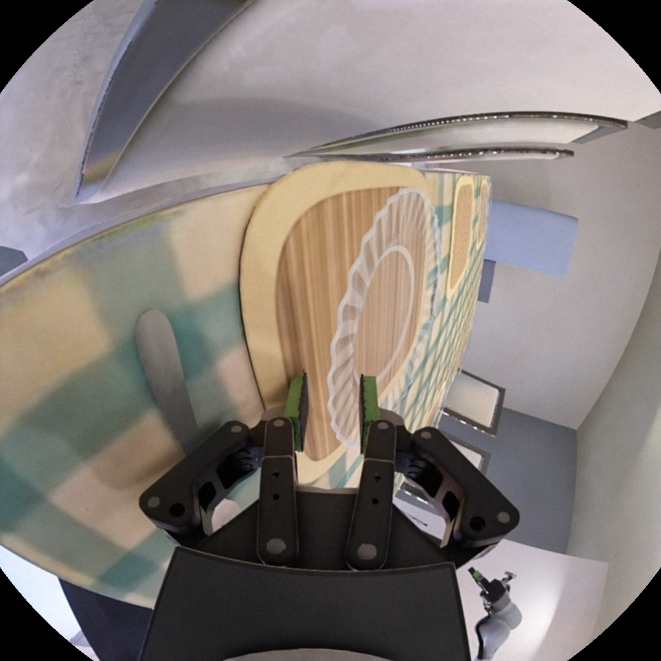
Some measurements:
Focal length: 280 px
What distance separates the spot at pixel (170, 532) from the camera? approx. 2.8 in
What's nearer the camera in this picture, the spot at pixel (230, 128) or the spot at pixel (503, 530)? the spot at pixel (503, 530)
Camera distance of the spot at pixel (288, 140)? approx. 9.9 in
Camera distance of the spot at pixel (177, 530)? approx. 2.7 in
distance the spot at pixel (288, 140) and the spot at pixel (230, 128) approx. 4.2 in
